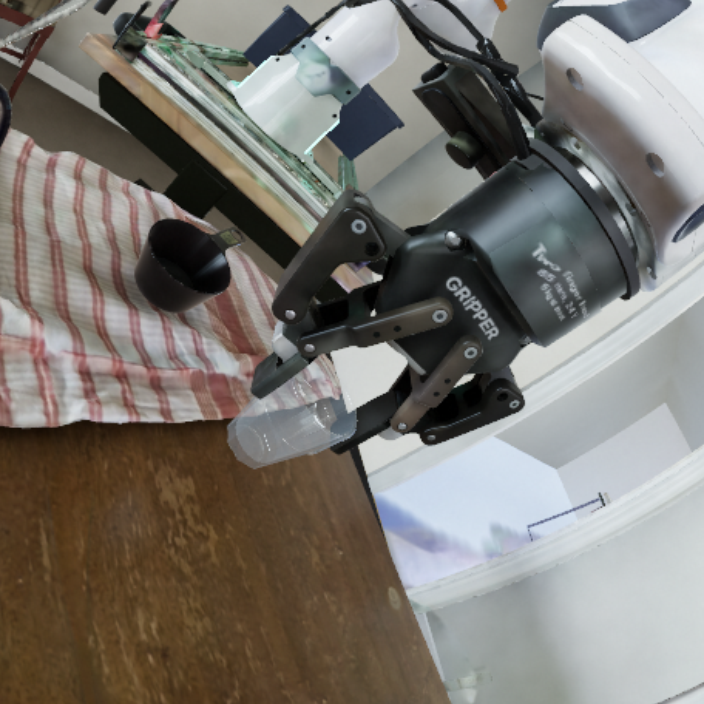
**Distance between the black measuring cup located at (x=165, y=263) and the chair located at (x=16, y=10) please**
Approx. 1.772 m

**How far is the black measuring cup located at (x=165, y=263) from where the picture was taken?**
Approx. 0.343 m

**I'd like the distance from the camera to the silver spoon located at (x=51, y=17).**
Approx. 0.143 m

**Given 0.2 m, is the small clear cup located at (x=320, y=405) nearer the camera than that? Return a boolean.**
False

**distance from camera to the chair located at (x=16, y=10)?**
Approx. 0.856 m

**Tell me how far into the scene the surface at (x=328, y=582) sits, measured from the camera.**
Approx. 0.297 m

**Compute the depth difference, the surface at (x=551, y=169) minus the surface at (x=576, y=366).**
Approx. -1.386 m

